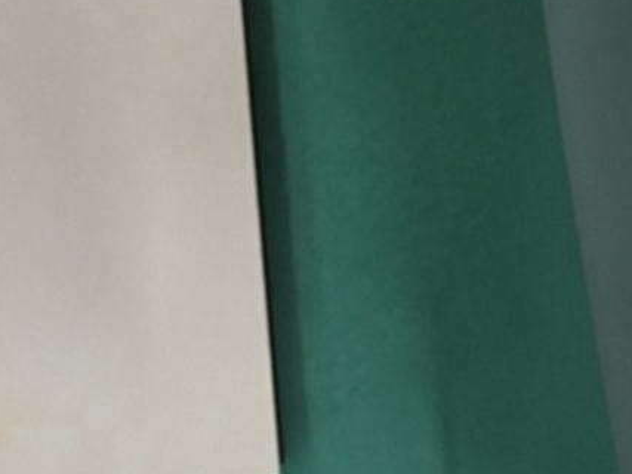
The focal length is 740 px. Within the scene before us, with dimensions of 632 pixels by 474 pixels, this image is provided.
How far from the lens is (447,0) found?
0.873 feet

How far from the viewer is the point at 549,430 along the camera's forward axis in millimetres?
272

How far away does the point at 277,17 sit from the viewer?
0.252 metres

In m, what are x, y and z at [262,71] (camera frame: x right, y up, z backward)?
(-0.018, 0.057, -0.251)

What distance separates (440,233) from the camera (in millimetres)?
264

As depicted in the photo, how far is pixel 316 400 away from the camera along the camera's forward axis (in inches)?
10.00

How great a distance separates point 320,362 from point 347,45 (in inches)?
4.30

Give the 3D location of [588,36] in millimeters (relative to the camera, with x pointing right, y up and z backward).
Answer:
(102, 75, -260)

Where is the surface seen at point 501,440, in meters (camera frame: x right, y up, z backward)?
(0.066, -0.070, -0.268)

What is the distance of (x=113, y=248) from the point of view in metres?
0.225

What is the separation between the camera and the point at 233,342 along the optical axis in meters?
0.232

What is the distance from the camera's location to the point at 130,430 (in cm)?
22.6

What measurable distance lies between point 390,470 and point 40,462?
107 millimetres

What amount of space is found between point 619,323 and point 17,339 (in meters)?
0.198

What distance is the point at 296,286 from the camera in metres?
0.253

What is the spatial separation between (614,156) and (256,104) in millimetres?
130
